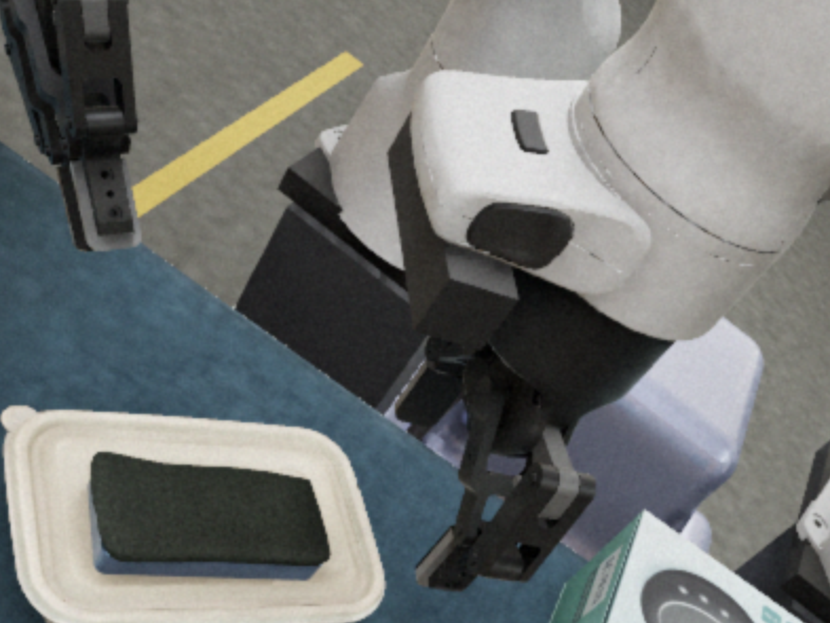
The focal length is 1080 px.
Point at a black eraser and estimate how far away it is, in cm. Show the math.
Position in the image: (227, 512)
Opposite edges: (88, 512), (324, 525)
Size in pixels = sqrt((324 - 88)^2 + (525 - 512)^2) = 236 px
Real size: about 11.4 cm
Distance from the camera = focal length * real size / size in pixels = 1080 * 11.4 / 236 = 52.2 cm
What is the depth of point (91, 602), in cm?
49.2
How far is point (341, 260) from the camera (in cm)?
82.3
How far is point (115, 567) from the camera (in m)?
0.492
